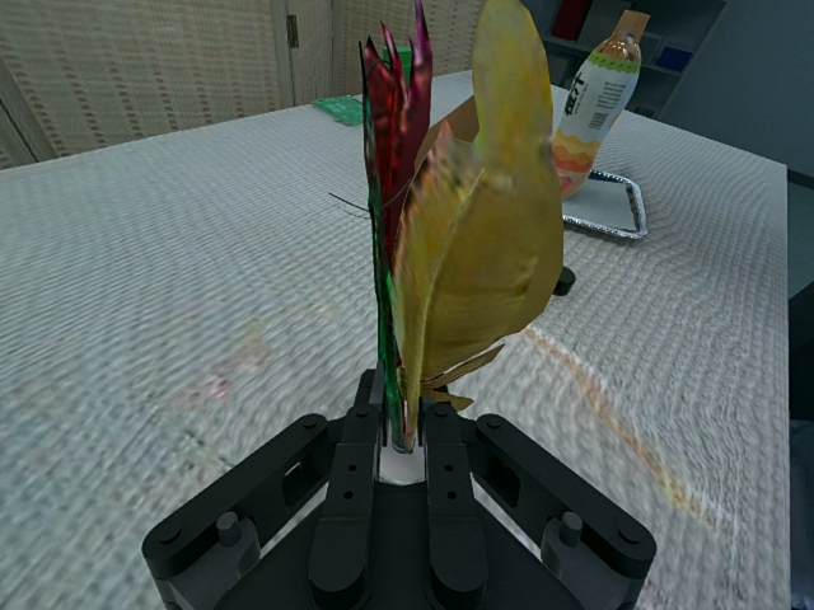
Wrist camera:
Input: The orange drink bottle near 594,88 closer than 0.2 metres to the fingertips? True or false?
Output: false
